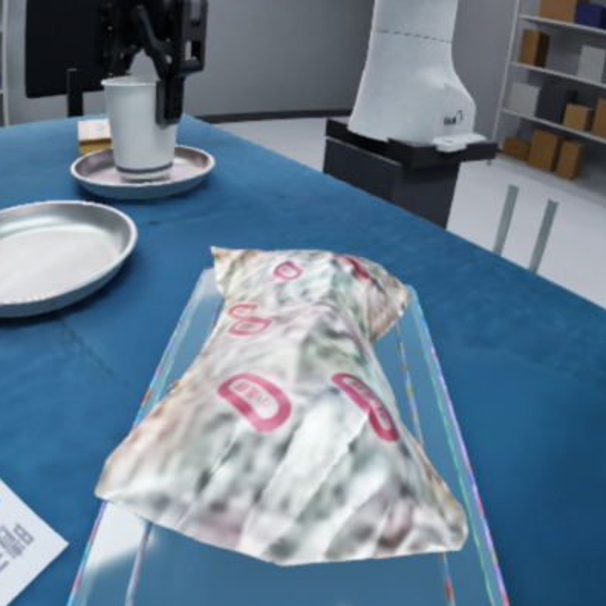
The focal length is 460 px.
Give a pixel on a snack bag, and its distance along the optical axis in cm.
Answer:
(303, 417), 10.5 cm

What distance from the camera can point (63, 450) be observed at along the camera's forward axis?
0.490ft

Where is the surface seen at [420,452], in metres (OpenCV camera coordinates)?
(0.034, 0.046, 0.130)

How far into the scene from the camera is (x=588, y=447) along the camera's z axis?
16.4 cm

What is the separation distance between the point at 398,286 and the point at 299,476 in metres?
0.126

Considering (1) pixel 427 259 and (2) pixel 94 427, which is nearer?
(2) pixel 94 427

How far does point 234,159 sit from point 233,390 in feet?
1.325

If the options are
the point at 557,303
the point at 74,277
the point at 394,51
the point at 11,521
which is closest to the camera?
the point at 11,521

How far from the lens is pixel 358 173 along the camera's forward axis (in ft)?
1.916

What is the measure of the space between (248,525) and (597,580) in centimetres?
11.9

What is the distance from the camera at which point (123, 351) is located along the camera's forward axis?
7.92 inches

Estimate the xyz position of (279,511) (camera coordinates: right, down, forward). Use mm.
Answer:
(-6, 47, 96)

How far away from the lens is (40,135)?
0.533 m

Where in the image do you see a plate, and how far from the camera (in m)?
(31, 247), 0.268 m

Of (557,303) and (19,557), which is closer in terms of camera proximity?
(19,557)

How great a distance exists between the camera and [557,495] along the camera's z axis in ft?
0.475

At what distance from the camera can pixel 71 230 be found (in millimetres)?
293

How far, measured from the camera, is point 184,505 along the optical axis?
0.319 feet

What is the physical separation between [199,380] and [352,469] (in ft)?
0.187

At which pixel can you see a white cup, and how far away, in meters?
(147, 156), 0.358 meters
